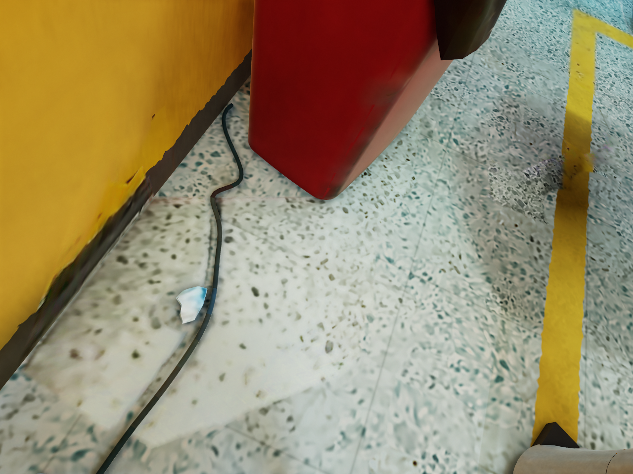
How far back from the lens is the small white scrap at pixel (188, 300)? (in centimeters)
60.1 centimeters
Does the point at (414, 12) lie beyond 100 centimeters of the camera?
No
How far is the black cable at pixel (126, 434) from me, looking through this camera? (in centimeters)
49.6 centimeters
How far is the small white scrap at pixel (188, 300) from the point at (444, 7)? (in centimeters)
46.8 centimeters
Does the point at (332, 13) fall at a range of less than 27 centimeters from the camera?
No
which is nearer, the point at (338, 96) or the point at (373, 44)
The point at (373, 44)
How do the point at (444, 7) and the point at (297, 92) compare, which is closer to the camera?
The point at (444, 7)
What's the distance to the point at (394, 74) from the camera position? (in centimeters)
50.8 centimeters
